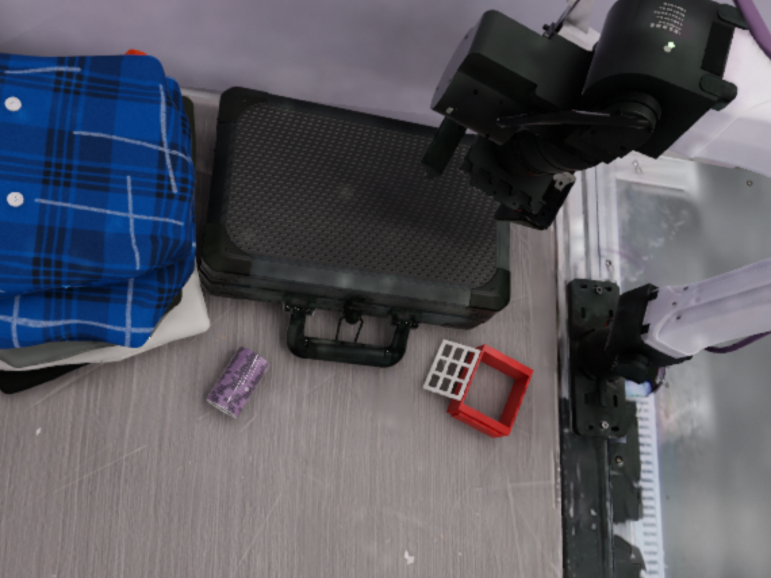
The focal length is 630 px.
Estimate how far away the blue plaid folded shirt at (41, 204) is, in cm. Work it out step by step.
True span ≈ 21.0 cm
Opposite edges: (37, 290), (48, 57)
Span in pixels = √((48 - 37)² + (290 - 57)²) = 233 px
Depth = focal length · true span / span in pixels = 630 · 21.0 / 233 = 56.8 cm
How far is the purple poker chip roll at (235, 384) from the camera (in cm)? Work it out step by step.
True span ≈ 7.0 cm
Opposite edges: (220, 410), (255, 353)
Span in pixels = √((255 - 220)² + (410 - 353)²) = 67 px
Depth = focal length · true span / span in pixels = 630 · 7.0 / 67 = 65.8 cm
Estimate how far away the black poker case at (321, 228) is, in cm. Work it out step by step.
True span ≈ 33.0 cm
Opposite edges: (207, 214), (509, 251)
Span in pixels = √((509 - 207)² + (251 - 214)²) = 304 px
Depth = focal length · true span / span in pixels = 630 · 33.0 / 304 = 68.4 cm
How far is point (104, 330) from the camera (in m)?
0.563
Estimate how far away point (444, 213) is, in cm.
69.2
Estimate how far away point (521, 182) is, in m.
0.535
